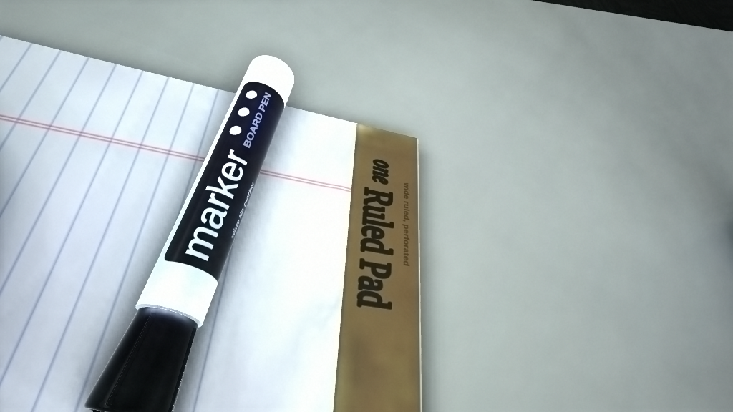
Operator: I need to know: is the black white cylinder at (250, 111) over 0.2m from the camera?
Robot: No.
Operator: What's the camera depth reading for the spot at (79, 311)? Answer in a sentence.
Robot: The camera is 0.111m from the spot at (79, 311).
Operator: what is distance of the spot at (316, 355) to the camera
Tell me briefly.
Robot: Looks like 0.123m.
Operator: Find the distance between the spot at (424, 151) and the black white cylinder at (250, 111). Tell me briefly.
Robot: Estimated: 0.077m.
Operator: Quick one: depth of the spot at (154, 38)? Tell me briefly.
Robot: About 0.168m.
